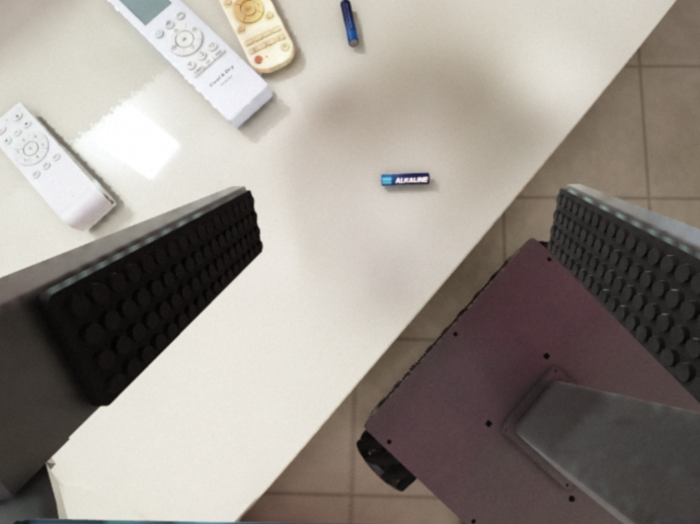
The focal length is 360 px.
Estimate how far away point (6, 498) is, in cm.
4.6
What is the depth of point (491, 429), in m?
0.751
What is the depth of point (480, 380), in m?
0.764
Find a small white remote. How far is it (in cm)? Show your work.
Pixel: (67, 174)
Opposite edges: (32, 184), (68, 151)
Size in the image = √((68 - 32)² + (184 - 151)²) = 49 px
Physical size ≈ 4.2 cm
Depth = focal length × physical size / size in the image = 360 × 4.2 / 49 = 30.9 cm
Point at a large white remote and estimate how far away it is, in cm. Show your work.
Pixel: (202, 47)
Opposite edges: (167, 60), (204, 23)
Size in the image = √((204 - 167)² + (60 - 23)²) = 52 px
Physical size ≈ 4.8 cm
Depth = focal length × physical size / size in the image = 360 × 4.8 / 52 = 33.2 cm
